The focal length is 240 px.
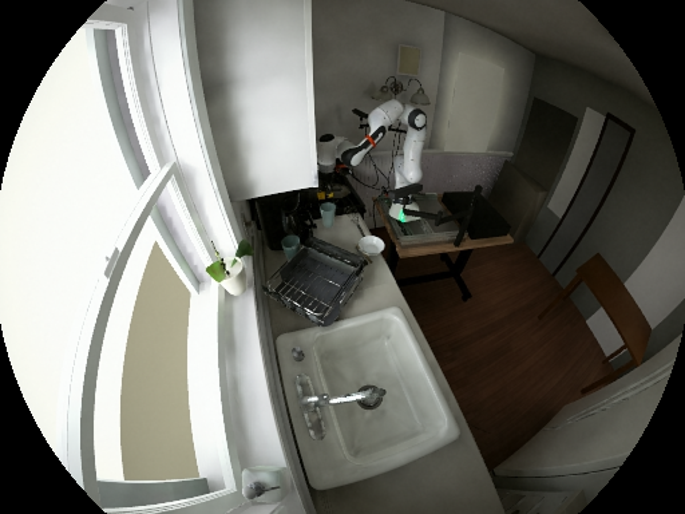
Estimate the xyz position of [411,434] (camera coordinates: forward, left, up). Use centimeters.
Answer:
(77.5, -28.4, -73.2)

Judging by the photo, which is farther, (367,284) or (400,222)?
(400,222)

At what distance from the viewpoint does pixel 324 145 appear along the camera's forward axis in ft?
3.206

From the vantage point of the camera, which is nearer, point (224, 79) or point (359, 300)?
point (224, 79)

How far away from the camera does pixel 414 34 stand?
52.96 inches

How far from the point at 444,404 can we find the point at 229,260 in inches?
35.73

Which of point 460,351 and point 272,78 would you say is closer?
point 272,78

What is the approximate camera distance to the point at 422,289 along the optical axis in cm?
219.5

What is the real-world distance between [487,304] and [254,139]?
236.4 centimetres

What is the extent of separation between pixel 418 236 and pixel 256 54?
1.251 metres

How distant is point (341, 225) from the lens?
1.410 metres

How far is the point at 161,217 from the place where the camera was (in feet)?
1.778

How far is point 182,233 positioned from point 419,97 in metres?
2.001

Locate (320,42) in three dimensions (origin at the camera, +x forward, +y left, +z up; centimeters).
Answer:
(130.0, 16.7, 162.5)

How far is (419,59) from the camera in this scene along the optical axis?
1.523 m

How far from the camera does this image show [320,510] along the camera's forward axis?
0.459 metres

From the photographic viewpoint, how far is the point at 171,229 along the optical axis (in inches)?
23.10
